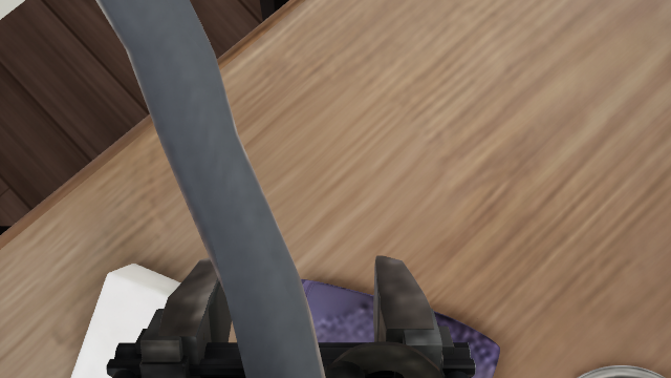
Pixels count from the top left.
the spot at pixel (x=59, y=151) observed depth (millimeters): 934
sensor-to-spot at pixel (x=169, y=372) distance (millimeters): 150
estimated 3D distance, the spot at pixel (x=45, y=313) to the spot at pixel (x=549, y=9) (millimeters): 285
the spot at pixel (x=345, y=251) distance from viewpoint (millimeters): 277
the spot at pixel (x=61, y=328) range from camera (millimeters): 265
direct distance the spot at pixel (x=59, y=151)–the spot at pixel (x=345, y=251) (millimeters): 803
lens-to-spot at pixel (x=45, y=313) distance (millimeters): 265
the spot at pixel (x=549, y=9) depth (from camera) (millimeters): 292
